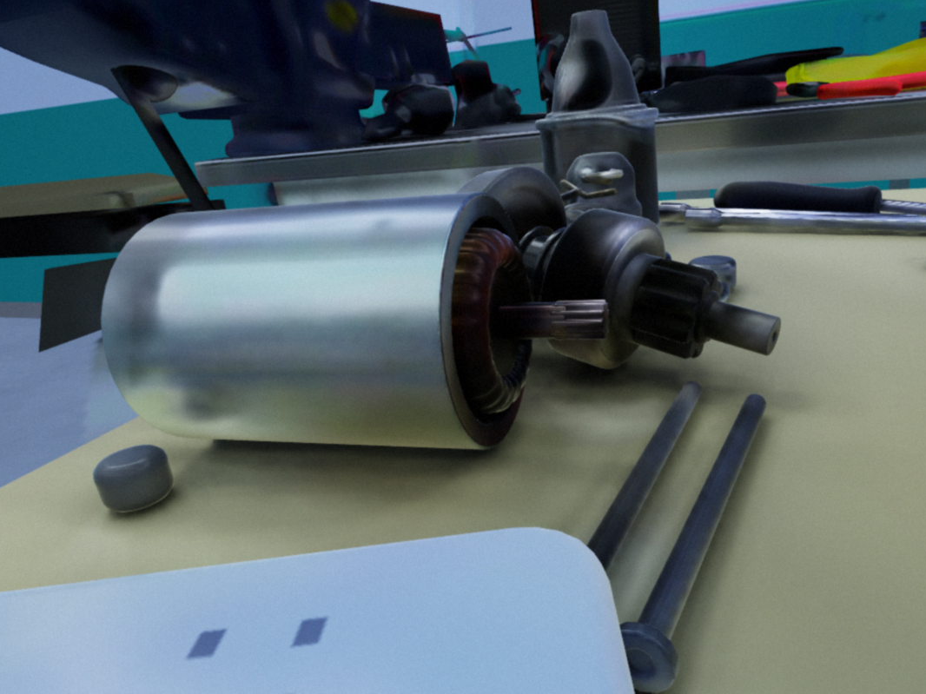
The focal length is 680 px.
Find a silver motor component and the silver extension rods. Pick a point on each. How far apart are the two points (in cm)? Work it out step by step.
Silver motor component: at (219, 360), depth ~ 15.7 cm
Silver extension rods: at (891, 223), depth ~ 34.8 cm
Gap in the image plane ~ 26.0 cm
Depth gap = 34.8 - 15.7 = 19.1 cm
Total distance = sqrt(gap in the image plane**2 + depth gap**2) = sqrt(26.0**2 + 19.1**2) = 32.3 cm
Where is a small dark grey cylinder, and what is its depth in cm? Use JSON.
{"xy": [139, 485], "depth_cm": 16.1}
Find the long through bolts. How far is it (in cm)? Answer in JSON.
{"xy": [662, 664], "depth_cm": 9.7}
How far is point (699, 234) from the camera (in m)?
0.40
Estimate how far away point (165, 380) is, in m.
0.16
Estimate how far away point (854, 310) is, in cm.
24.8
